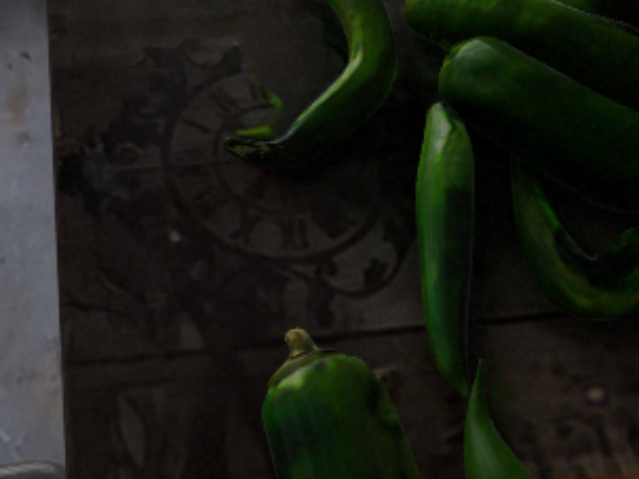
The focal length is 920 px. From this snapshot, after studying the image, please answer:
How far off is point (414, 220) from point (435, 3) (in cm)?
7.8

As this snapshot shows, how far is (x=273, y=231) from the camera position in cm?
28.0

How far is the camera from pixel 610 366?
10.74 inches

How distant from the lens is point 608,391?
0.27m

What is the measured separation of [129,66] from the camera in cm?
30.6

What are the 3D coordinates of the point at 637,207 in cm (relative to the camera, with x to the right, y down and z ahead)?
(9.5, -1.0, 29.1)

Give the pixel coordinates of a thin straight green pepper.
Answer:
[441, 256]

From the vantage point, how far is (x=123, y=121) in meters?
0.29

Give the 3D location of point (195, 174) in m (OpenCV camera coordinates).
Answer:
(-0.039, -0.021, 0.287)

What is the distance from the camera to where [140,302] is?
26.1 centimetres

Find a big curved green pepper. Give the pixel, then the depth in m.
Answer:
[528, 93], 0.284 m

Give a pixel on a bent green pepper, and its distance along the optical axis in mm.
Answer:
(370, 64), 301 mm

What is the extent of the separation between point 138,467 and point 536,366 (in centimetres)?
11.5

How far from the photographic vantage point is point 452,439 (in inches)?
9.99

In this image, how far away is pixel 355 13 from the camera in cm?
31.2
